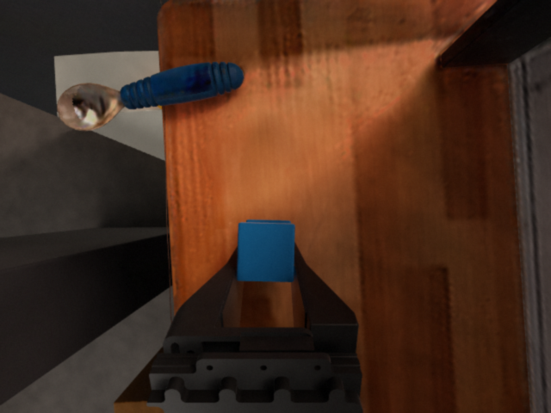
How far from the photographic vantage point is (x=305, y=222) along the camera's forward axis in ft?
0.768

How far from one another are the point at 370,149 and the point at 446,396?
0.180 m

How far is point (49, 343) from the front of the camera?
13.95 inches

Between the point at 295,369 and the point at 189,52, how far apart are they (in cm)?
21.5

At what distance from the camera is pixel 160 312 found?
3.207 feet

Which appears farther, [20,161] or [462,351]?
[20,161]

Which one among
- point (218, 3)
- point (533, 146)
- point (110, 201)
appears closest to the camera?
point (533, 146)

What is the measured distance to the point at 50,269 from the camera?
35.6cm

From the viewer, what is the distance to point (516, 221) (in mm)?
231

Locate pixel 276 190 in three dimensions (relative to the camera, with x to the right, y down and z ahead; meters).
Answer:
(0.001, -0.011, 0.235)

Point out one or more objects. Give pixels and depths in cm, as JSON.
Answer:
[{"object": "blue toy", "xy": [254, 244], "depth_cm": 17.5}, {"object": "spoon", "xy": [80, 102], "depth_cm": 24.0}]

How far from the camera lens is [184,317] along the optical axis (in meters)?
0.143

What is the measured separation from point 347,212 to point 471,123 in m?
0.107

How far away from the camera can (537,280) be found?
8.51 inches

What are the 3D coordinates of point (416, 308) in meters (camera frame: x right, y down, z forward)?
(0.098, 0.071, 0.232)

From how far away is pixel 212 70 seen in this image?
217 mm

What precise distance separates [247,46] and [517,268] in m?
0.245

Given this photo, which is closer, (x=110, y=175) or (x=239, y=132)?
(x=239, y=132)
